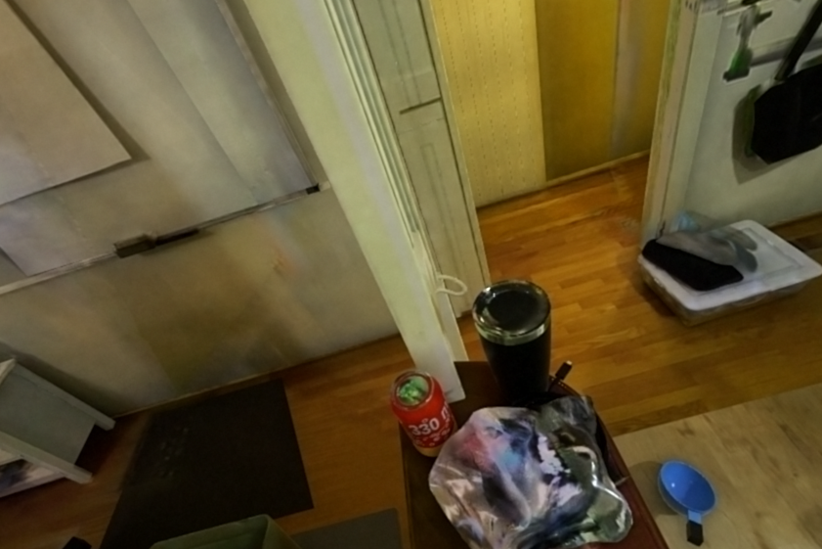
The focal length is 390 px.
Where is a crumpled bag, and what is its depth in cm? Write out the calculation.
Pixel: (511, 471)
Opposite edges: (454, 526), (606, 443)
Size in the image = sqrt((606 - 454)**2 + (526 - 443)**2) = 173 px
Real size ~ 19.6 cm
Distance = focal length * real size / size in the image = 390 * 19.6 / 173 = 44.2 cm
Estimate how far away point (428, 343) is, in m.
0.487
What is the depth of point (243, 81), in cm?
122.3
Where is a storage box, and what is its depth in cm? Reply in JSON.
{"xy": [717, 312], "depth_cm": 166.0}
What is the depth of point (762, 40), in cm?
138.2
